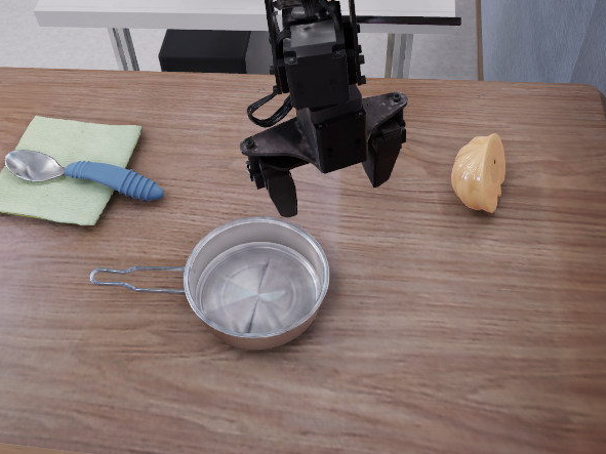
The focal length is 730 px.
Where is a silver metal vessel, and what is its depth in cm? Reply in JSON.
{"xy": [269, 273], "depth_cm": 53.0}
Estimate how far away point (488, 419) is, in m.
0.45
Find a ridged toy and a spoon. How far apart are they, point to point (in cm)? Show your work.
Ridged toy: pixel (474, 160), depth: about 51.9 cm
Spoon: pixel (133, 186), depth: about 57.5 cm
Offset across the image: about 25.0 cm
Depth offset = 57.5 - 51.9 = 5.6 cm
Straight-line distance = sqrt(offset across the image^2 + depth offset^2) = sqrt(25.0^2 + 5.6^2) = 25.6 cm
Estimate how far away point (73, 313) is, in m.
0.53
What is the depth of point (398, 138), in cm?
44.4
